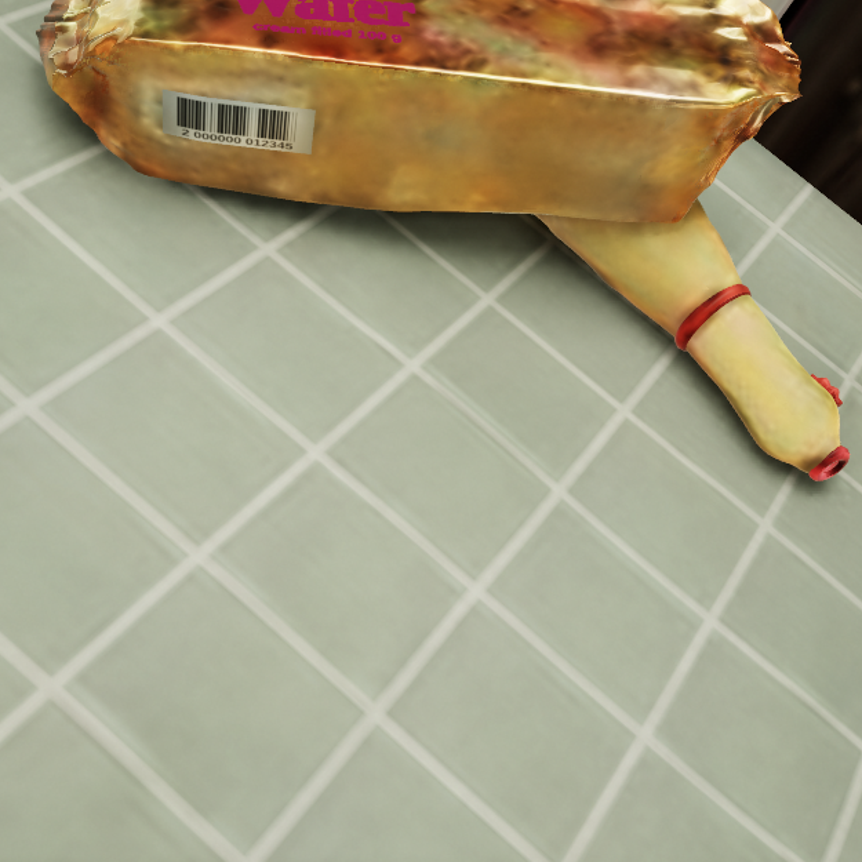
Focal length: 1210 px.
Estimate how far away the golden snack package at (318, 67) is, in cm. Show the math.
True size ≈ 17.9 cm
Endpoints: (37, 30), (761, 126)
Apparent size = √((761 − 37)² + (126 − 30)²) = 730 px
Distance = focal length × true size ÷ apparent size = 1210 × 17.9 ÷ 730 = 29.7 cm
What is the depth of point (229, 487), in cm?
25.4
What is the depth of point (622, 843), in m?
0.241
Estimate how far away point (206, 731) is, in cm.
22.0
